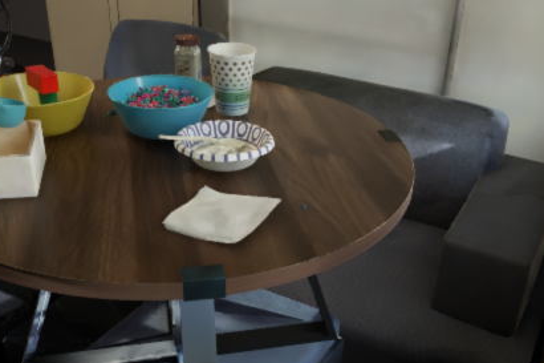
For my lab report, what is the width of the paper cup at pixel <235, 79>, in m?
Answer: Probably around 0.070 meters.
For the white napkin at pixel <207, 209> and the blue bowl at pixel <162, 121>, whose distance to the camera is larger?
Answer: Looks like the blue bowl.
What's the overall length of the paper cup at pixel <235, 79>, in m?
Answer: around 0.136 meters
